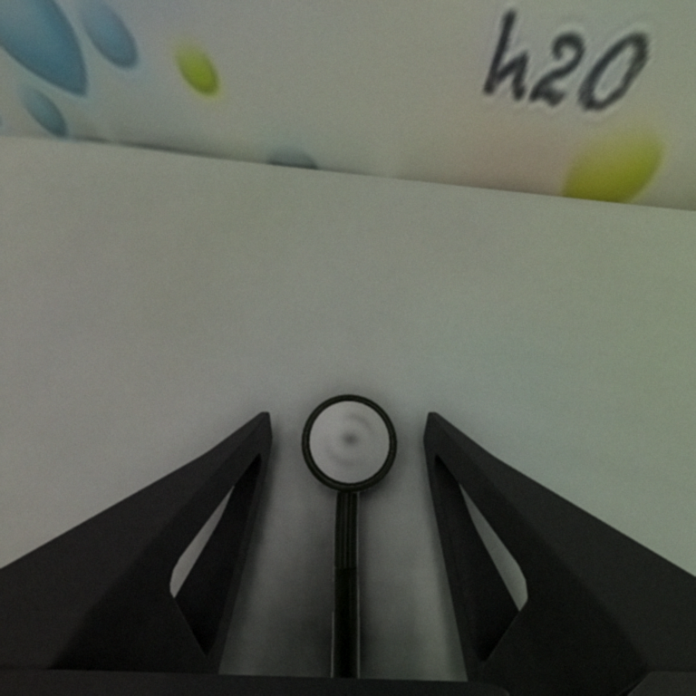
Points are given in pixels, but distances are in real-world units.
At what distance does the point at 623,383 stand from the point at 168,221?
0.857 feet

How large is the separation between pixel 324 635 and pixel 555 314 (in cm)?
17.0

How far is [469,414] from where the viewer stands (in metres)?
0.13

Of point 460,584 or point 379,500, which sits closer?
point 460,584

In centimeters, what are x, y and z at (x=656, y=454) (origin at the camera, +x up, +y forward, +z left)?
(-4.3, 12.3, -12.6)

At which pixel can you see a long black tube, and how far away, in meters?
(343, 584), 0.092 meters

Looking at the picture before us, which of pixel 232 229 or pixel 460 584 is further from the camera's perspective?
pixel 232 229

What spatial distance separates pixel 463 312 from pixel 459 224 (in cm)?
6.9

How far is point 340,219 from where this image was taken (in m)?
0.19

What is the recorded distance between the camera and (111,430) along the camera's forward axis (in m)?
0.12

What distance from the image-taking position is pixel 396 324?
152 mm

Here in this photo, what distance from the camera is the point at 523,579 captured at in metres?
0.10

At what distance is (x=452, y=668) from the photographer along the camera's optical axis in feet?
0.30

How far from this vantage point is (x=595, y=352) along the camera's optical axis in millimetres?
146

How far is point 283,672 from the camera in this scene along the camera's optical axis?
9.0 centimetres

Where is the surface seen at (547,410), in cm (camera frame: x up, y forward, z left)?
(-2.7, 13.1, -8.7)

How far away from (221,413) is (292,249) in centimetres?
10.1

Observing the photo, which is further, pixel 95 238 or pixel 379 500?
pixel 95 238
